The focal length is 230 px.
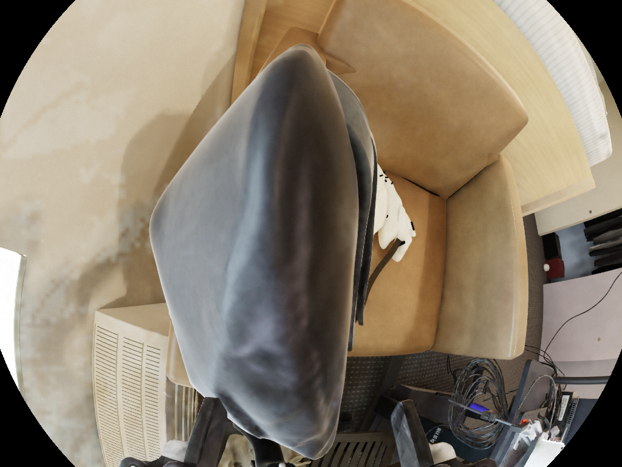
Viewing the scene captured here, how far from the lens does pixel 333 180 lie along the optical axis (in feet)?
0.296

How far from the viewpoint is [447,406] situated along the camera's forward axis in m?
0.747

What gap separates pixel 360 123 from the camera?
0.121 metres

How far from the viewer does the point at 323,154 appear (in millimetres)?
80

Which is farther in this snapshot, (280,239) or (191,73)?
(191,73)

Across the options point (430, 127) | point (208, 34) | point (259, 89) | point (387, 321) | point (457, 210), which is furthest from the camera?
point (457, 210)

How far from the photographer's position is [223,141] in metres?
0.087

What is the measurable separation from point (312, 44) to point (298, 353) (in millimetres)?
491

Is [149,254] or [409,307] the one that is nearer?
[149,254]

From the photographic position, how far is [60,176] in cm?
11.4

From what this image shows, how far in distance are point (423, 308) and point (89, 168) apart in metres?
0.779

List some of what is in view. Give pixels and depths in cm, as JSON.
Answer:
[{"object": "black backpack", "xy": [284, 328], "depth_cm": 7.9}]

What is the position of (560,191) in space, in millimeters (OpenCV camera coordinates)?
(1311, -221, 662)

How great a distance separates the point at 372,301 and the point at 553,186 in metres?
1.166

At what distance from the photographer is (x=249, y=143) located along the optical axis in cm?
6.3

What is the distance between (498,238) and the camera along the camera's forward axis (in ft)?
1.566

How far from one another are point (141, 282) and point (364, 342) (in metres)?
0.529

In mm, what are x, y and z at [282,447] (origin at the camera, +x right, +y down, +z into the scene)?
(-58, 429, 313)
